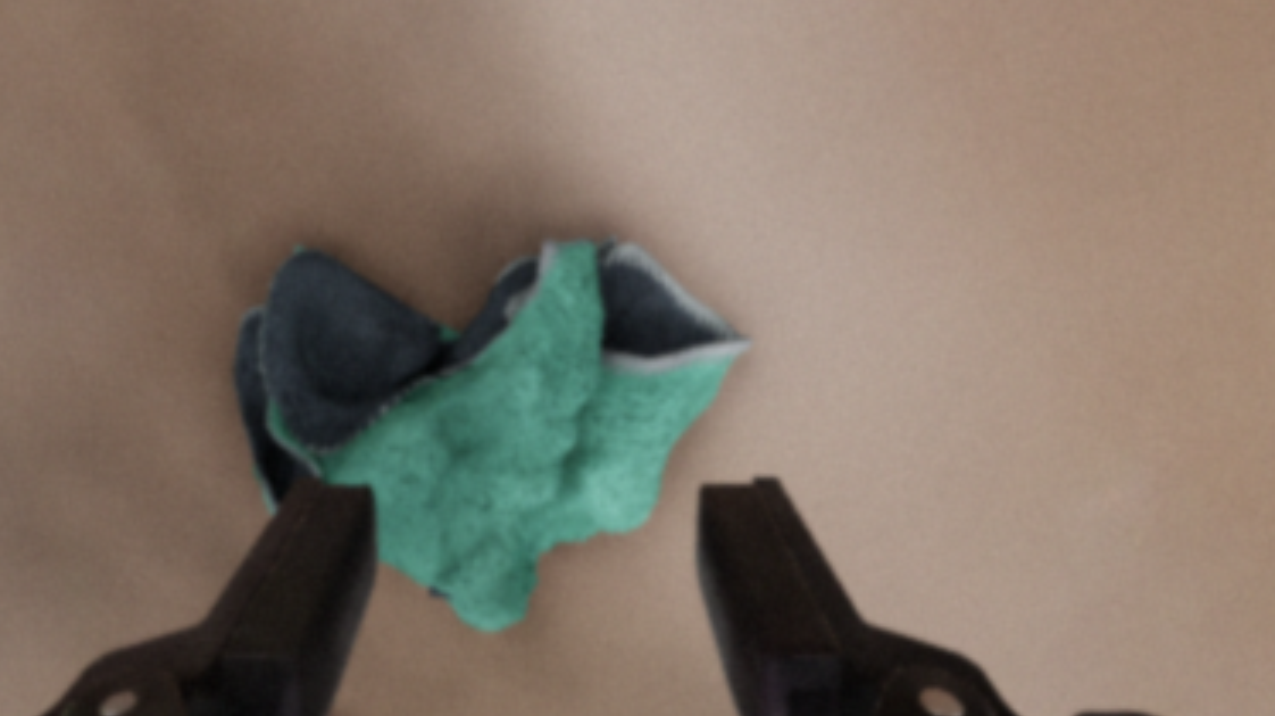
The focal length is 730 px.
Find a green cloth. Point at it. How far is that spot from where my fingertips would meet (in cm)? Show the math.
Where the fingertips would meet: at (537, 503), depth ~ 15.3 cm
Green cloth: at (560, 373), depth ~ 21.2 cm
Ahead = object depth - fingertip depth = 21.2 - 15.3 = 5.9 cm
Right of the fingertips ~ 0.6 cm
Down from the fingertips ~ -1.8 cm
Distance = sqrt(ahead**2 + right**2 + down**2) = sqrt(5.9**2 + 0.6**2 + (-1.8)**2) = 6.2 cm
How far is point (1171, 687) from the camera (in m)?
0.270
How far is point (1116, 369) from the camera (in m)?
0.241
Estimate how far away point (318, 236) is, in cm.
23.1
